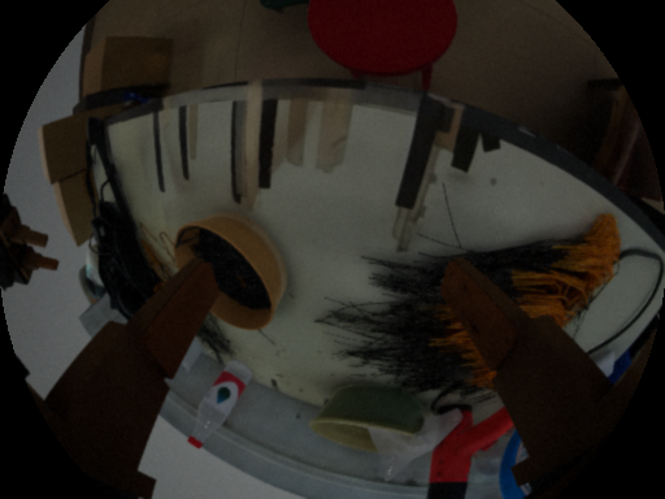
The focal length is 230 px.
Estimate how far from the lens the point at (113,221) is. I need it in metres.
Approx. 0.300 m
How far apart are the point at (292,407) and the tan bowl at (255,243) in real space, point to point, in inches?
Approx. 17.7 in
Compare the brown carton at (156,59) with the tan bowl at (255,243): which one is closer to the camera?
The tan bowl
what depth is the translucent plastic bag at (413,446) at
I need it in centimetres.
Approx. 23.3 cm
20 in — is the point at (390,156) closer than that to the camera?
Yes
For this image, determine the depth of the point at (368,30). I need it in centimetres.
Approx. 30.0 cm
